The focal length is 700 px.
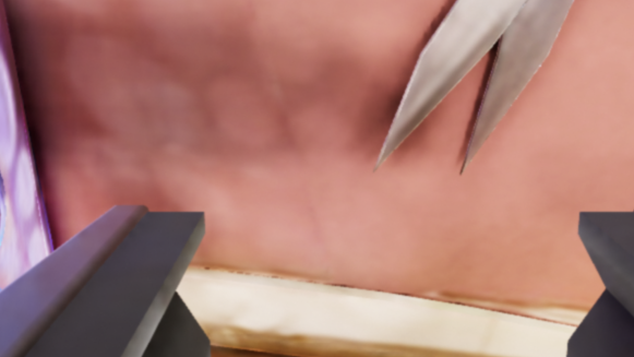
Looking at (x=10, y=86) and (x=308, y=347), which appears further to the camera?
(x=308, y=347)

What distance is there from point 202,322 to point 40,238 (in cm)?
6.3

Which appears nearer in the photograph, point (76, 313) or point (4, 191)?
point (76, 313)

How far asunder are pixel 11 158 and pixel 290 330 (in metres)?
0.111

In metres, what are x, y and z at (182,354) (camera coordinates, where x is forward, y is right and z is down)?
(0.087, -0.017, 0.022)

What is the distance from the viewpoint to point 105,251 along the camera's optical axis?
0.076 metres

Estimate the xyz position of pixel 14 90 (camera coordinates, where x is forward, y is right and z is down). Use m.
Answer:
(0.191, -0.082, -0.024)

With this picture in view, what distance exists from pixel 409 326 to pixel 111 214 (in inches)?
6.85

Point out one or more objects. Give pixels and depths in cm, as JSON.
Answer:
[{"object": "scissors", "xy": [476, 24], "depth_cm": 18.1}]

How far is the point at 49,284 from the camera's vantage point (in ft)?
0.219

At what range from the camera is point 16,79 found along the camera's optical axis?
0.195 metres

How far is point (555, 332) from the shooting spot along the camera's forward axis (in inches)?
9.67

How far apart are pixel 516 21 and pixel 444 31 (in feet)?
0.063

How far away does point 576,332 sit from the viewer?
0.313 ft

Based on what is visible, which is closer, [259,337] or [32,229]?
[32,229]

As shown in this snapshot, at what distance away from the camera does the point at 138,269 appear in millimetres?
73

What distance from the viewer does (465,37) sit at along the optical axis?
0.183 metres

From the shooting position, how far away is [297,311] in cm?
24.2
